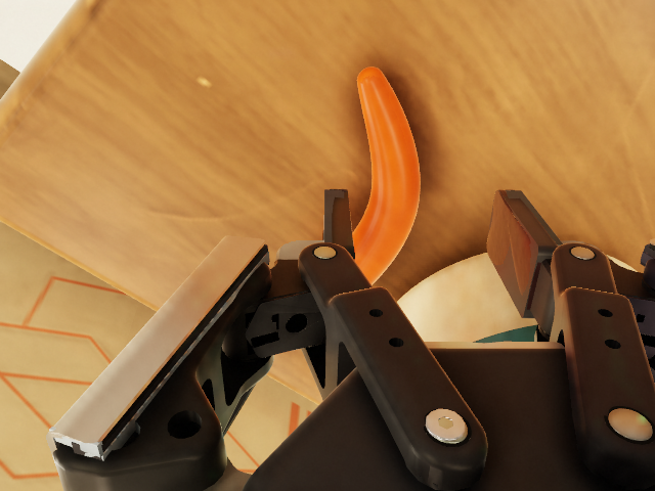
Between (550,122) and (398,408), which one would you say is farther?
(550,122)

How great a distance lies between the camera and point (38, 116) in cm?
17.0

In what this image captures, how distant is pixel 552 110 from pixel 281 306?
106 millimetres

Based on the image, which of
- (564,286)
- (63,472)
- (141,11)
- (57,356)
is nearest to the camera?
(63,472)

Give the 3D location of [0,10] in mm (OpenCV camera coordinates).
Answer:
(-418, -300, 741)

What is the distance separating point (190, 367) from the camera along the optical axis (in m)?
0.095

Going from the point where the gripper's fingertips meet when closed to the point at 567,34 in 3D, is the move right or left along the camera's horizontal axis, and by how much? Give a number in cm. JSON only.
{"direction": "right", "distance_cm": 3.8}

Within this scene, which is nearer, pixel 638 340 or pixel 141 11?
pixel 638 340

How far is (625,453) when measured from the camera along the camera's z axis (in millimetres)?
76

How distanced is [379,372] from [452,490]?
2.0 centimetres

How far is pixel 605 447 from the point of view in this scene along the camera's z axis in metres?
0.077

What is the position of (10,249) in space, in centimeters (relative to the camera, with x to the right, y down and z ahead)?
(-13.2, 0.1, 24.2)

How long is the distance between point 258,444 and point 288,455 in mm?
212

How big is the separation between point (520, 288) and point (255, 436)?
0.180 metres

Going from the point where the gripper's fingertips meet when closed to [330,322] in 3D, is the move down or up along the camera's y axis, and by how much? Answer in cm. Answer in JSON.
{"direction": "down", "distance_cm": 2.4}

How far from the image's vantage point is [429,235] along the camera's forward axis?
0.672ft

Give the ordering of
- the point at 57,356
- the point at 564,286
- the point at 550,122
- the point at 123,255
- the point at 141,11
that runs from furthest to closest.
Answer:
the point at 57,356
the point at 123,255
the point at 550,122
the point at 141,11
the point at 564,286

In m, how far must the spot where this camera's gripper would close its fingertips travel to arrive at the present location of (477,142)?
0.030

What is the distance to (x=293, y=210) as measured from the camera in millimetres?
196

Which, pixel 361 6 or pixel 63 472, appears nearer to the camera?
pixel 63 472

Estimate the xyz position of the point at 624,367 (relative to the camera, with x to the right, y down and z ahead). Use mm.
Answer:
(46, 19, 89)

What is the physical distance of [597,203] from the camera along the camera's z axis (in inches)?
7.76

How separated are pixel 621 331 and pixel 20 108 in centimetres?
16.6

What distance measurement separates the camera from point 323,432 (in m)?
0.086

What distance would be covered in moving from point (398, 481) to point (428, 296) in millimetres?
129

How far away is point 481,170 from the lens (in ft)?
0.613

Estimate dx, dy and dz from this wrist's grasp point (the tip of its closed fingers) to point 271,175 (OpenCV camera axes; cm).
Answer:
(-4.5, -1.3, 1.1)
